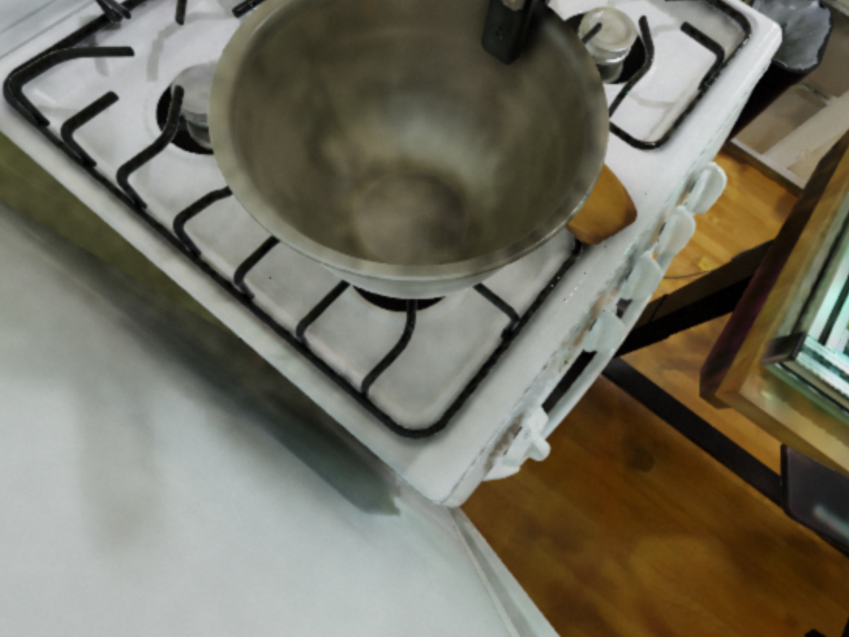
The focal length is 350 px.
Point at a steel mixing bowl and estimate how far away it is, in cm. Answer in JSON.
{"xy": [385, 161], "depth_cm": 25.0}
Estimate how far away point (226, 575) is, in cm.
11.3
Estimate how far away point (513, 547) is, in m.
1.09
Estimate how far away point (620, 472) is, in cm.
117.2
